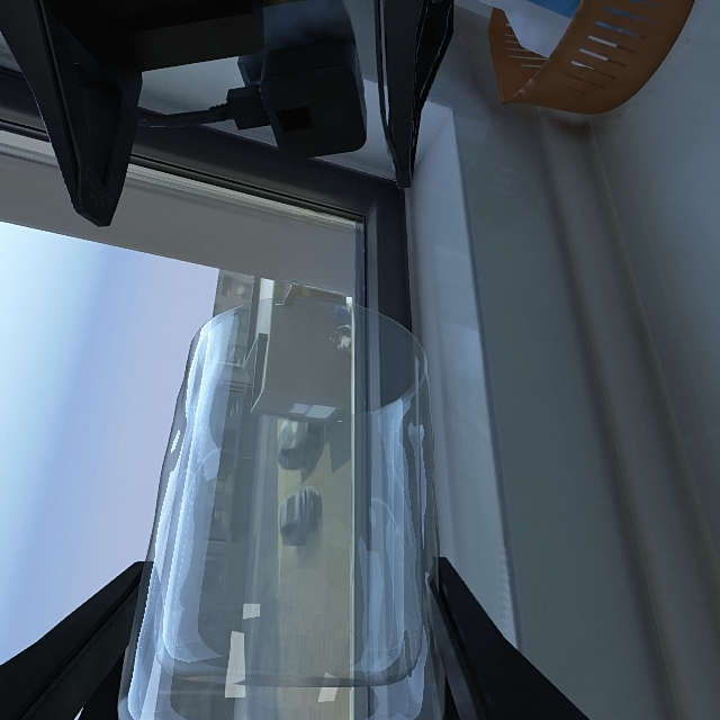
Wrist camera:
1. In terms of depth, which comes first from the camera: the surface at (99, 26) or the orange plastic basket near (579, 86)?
The surface at (99, 26).
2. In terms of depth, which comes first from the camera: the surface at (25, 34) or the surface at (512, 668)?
The surface at (512, 668).
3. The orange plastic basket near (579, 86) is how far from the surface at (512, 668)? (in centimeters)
55.1 centimeters.
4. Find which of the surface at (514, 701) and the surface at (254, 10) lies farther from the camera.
The surface at (254, 10).
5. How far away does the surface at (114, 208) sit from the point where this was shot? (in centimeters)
18.9 centimeters.
